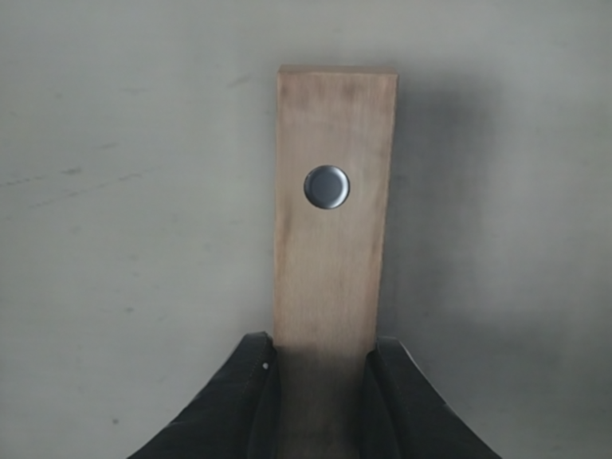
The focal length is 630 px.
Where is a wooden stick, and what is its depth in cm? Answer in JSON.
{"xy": [318, 206], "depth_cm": 9.9}
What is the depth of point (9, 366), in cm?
15.1
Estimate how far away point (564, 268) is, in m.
0.136
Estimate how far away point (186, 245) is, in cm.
13.7
